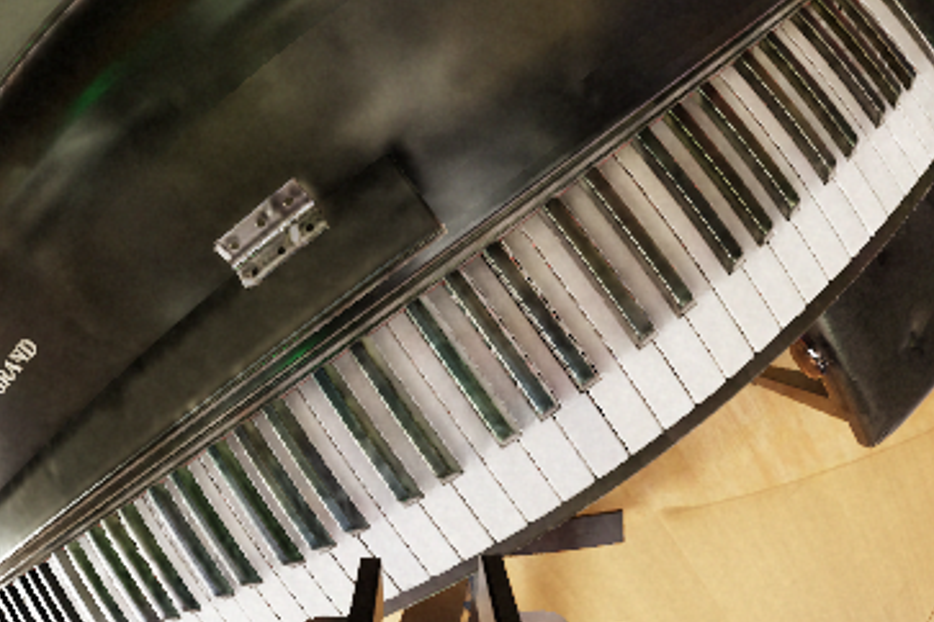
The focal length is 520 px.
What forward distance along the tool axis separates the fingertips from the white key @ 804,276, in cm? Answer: 11.5
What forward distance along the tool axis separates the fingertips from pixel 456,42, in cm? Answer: 3.8
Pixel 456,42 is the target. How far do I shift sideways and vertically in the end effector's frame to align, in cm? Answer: right 1.0, up 17.7
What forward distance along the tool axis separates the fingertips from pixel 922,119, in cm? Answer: 10.2
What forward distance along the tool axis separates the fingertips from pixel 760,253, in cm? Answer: 12.3
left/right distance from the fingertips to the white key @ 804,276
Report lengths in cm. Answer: right 22.8
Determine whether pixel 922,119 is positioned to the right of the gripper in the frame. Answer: Yes
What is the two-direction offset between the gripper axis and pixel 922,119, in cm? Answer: right 36.0, up 20.0
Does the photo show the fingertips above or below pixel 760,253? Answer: Below
